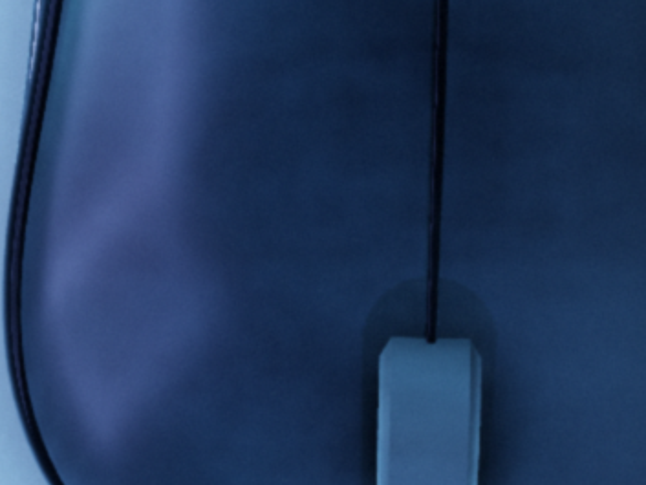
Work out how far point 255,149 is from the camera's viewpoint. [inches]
approximately 3.2 in
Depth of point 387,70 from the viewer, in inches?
approximately 3.1 in
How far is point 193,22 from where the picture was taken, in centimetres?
approximately 8.1 cm
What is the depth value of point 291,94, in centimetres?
approximately 8.1 cm
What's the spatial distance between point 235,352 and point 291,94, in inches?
approximately 0.7 in
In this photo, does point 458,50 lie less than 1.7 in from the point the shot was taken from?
no
